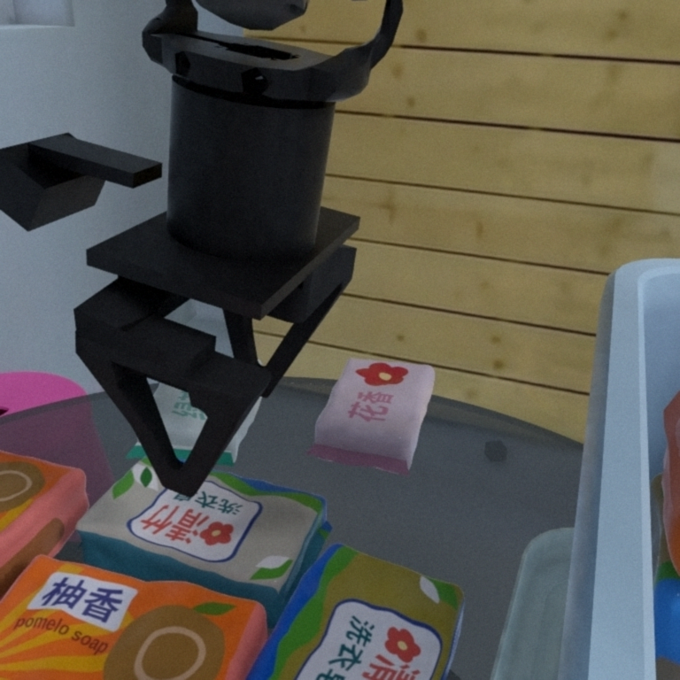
Input: What is the depth value of the pink soap packet near x=375, y=401?
Output: About 43.1 cm
Input: What is the depth value of the spot at pixel x=445, y=76?
Output: About 100.7 cm
Input: What is the depth value of the spot at pixel x=194, y=19?
Output: About 24.4 cm
